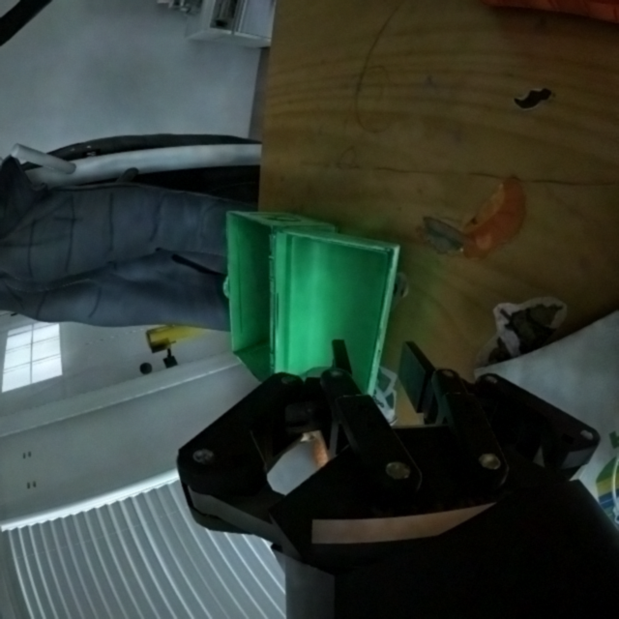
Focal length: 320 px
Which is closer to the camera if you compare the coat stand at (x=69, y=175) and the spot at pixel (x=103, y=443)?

The coat stand at (x=69, y=175)

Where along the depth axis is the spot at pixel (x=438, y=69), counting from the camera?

Approximately 13.5 cm

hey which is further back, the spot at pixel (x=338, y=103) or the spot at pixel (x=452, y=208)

The spot at pixel (x=338, y=103)

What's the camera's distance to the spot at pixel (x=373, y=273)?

Approximately 21.3 cm

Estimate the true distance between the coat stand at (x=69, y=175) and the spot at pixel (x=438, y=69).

Approximately 46.5 cm

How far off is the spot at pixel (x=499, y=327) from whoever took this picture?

Approximately 15.2 cm

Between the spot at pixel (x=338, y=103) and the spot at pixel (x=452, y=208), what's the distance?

Approximately 12.0 cm

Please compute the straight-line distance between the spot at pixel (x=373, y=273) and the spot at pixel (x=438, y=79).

Approximately 13.3 cm

